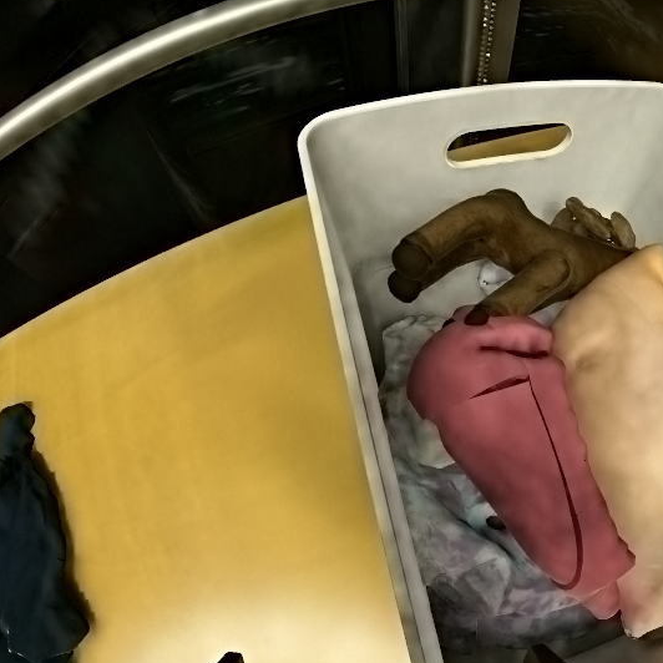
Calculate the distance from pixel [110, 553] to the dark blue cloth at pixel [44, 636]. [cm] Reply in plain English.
The segment joining pixel [110, 553] and the dark blue cloth at pixel [44, 636] has a length of 9.9 cm.
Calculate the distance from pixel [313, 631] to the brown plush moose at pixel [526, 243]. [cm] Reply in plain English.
The segment joining pixel [313, 631] and the brown plush moose at pixel [526, 243] has a length of 31.9 cm.
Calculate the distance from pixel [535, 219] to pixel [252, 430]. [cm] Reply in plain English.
The segment joining pixel [535, 219] and pixel [252, 430] has a length of 26.8 cm.
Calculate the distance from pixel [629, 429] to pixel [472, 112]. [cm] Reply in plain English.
The segment joining pixel [629, 429] and pixel [472, 112] has a length of 21.1 cm.
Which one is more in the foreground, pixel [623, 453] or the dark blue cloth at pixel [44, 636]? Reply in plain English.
From the camera's viewpoint, the closer of pixel [623, 453] and the dark blue cloth at pixel [44, 636] is pixel [623, 453].
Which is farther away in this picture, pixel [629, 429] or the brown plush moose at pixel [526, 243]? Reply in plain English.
In terms of distance to the camera, between pixel [629, 429] and the brown plush moose at pixel [526, 243] the larger belongs to the brown plush moose at pixel [526, 243].
